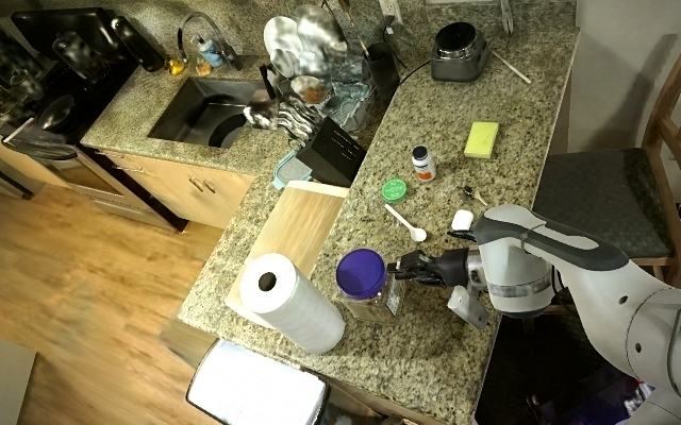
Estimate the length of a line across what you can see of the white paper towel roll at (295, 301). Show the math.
Actual size ≈ 12.6 cm
Opposite edges: (271, 326), (313, 284)
Size in the image = sqrt((313 - 271)^2 + (326 - 284)^2) = 59 px
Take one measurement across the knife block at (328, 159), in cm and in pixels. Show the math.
Actual size ≈ 18.7 cm
Opposite edges: (312, 177), (351, 136)
Size in the image = sqrt((351 - 312)^2 + (177 - 136)^2) = 57 px
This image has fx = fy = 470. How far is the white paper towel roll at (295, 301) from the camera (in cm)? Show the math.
Distance from the camera = focal length * actual size / size in the image = 470 * 12.6 / 59 = 100.4 cm
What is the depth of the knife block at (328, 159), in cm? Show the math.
Distance from the camera = focal length * actual size / size in the image = 470 * 18.7 / 57 = 154.2 cm
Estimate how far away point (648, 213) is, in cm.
139.4
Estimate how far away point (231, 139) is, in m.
2.182
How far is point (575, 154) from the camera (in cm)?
158.2
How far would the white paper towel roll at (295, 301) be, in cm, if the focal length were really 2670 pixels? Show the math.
Distance from the camera = focal length * actual size / size in the image = 2670 * 12.6 / 59 = 570.2 cm
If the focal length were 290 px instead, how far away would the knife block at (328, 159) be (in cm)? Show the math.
Distance from the camera = focal length * actual size / size in the image = 290 * 18.7 / 57 = 95.1 cm
